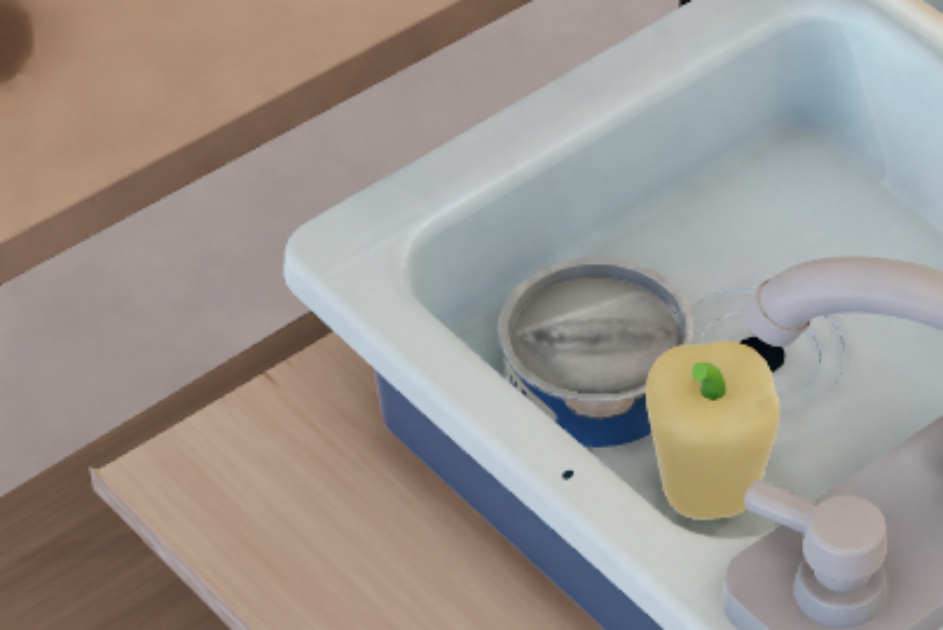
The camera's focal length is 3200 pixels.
The real-world width of the yellow bell pepper located at (731, 448) is close to 4.0 centimetres.
The distance between the lens and the yellow bell pepper located at (731, 448) is 100.8 centimetres.
Lengthwise, the yellow bell pepper located at (731, 448) comes in at around 5.8 centimetres.
